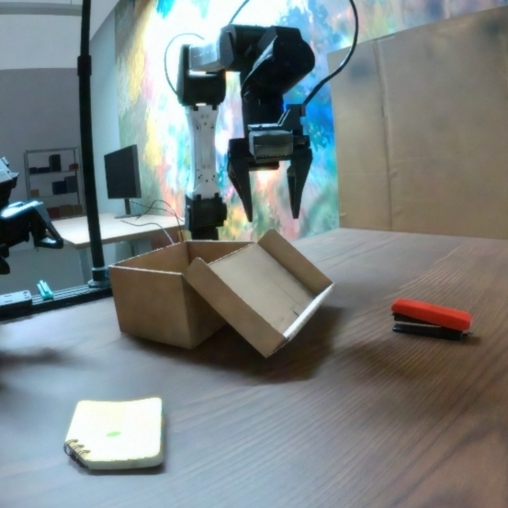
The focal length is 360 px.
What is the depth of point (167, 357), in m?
0.402
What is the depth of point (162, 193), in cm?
232.8
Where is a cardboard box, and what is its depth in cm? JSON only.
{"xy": [172, 302], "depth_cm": 42.3}
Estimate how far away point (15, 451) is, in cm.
21.8
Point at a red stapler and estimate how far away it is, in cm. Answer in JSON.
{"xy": [452, 329], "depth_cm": 35.0}
